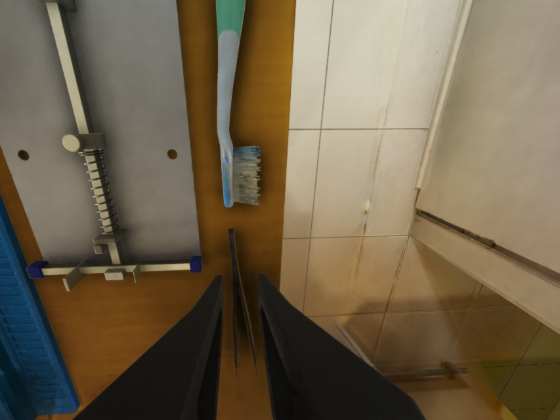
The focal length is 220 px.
**Question:** Q: lateral offset of the circuit board holder seen at (120, 195) from the end effector's fingertips. In centimetres, please.
**Answer:** Left by 5.6 centimetres.

**Question:** Please state the horizontal and vertical adjustment that aligns the gripper's axis with pixel (111, 7). In centimetres, please.
**Answer:** Left by 4.5 centimetres, up by 11.5 centimetres.

**Question:** lateral offset of pixel (81, 98) from the gripper fingers in centimetres?
**Answer:** Left by 5.9 centimetres.

**Question:** Report the distance the circuit board holder seen at (120, 195) lies ahead of the fingertips along the gripper's heading. In centimetres, please.
**Answer:** 1.4 centimetres.

**Question:** Along the line the hand is pointing, how far ahead of the fingertips does pixel (111, 7) lie in centimetres?
**Answer:** 2.0 centimetres.

**Question:** Measured only along the gripper's pointing direction, how far away from the fingertips is pixel (81, 98) in centimetres?
**Answer:** 1.1 centimetres.

